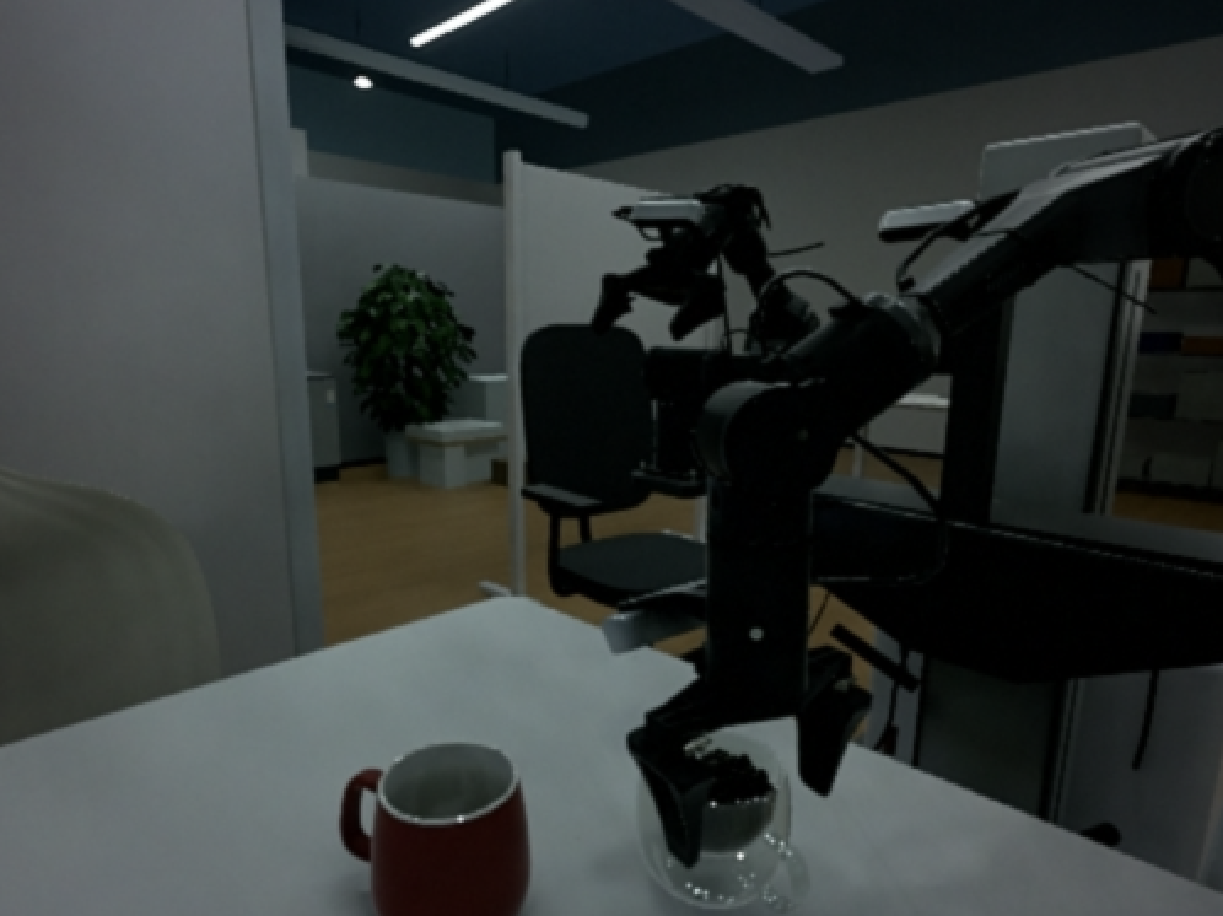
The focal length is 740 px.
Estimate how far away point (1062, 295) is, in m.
0.811
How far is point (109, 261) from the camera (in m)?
1.416
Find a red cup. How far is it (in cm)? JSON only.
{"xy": [450, 900], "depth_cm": 39.6}
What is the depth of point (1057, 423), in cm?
83.1
